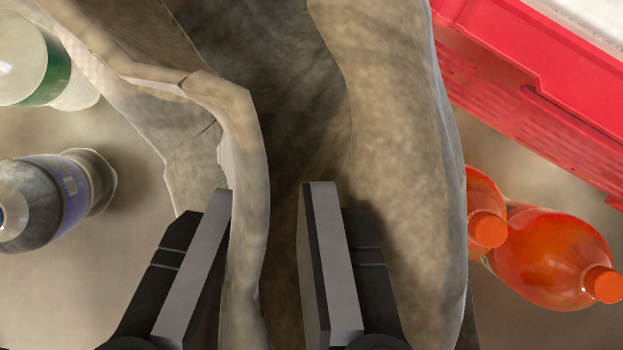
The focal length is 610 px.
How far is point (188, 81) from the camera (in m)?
0.084
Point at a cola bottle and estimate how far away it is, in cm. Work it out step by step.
Location: (16, 184)
Edges: (26, 155), (58, 237)
Apparent size = √((58 − 26)² + (237 − 155)²) = 88 px
Physical size ≈ 8.7 cm
Distance = focal length × physical size / apparent size = 610 × 8.7 / 88 = 60.3 cm
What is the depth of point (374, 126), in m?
0.127
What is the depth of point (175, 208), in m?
0.147
